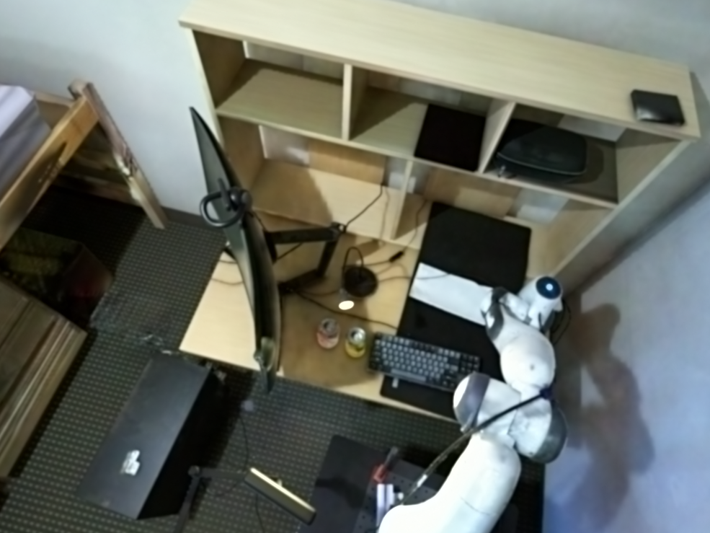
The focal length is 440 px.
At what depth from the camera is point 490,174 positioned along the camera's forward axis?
1214mm

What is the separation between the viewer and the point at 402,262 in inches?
63.99

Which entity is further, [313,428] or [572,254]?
[313,428]

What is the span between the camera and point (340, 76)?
4.440 feet

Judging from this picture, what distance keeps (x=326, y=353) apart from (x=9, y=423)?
1.36 m

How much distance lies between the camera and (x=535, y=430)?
0.81 meters

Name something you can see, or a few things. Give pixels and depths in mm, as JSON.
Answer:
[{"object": "white paper sheet", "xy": [467, 306], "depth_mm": 1552}, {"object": "black flat square", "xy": [440, 133], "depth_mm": 1254}, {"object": "small black flat box", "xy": [657, 113], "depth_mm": 947}, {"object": "monitor", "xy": [222, 184], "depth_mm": 1015}, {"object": "black desk mat", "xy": [493, 251], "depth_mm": 1637}, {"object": "black case", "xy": [529, 151], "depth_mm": 1125}]

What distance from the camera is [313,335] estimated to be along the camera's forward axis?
148.1 centimetres

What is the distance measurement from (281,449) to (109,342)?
1.02 metres

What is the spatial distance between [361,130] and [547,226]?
90.2 cm

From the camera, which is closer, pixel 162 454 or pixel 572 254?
pixel 572 254

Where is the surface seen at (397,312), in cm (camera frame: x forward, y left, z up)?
(153.4, -15.2, -16.2)

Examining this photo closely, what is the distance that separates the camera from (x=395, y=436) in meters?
2.08

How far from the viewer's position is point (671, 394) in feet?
4.34

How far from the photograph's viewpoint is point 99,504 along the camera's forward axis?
1.49 meters

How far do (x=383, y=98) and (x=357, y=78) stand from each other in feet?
0.73

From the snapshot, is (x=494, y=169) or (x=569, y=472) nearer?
(x=494, y=169)

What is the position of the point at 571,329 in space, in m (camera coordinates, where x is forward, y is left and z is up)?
(2.077, -1.042, -0.300)
